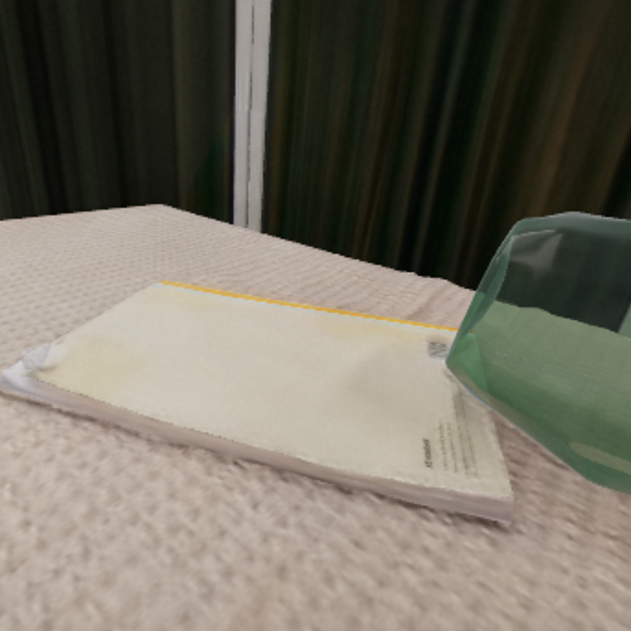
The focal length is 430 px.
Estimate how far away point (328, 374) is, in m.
0.21
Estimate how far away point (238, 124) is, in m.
0.65
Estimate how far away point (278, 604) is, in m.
0.12
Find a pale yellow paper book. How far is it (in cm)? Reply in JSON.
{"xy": [208, 376], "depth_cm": 20.1}
